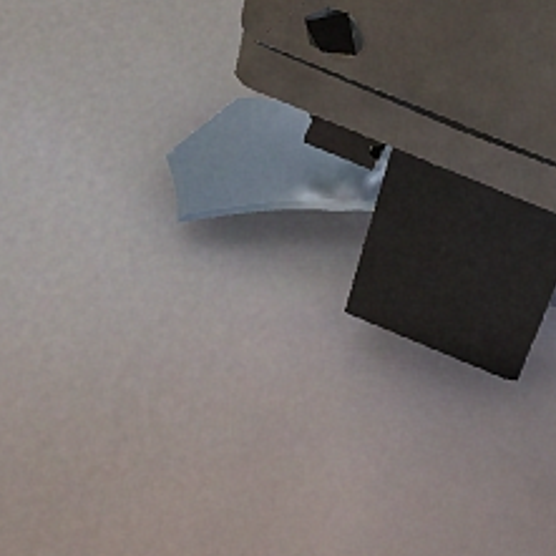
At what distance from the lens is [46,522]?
0.283 meters

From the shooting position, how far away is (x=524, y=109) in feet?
0.584

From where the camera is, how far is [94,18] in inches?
14.35

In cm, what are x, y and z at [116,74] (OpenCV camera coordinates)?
(-2.7, -3.4, 35.2)

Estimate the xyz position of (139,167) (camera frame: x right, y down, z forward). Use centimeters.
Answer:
(-2.2, -1.8, 33.4)

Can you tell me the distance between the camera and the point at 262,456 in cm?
28.7

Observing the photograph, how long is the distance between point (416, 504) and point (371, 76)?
0.107 m

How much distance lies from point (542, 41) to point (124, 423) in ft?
0.444

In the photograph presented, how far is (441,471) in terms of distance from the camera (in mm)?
281

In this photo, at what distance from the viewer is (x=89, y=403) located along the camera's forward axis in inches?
11.72

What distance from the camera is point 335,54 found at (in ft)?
0.598

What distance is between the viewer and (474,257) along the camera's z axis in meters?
0.276

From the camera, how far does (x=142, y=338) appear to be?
30.6 centimetres

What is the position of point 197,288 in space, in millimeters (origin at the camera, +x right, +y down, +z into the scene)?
(-12, 1, 312)
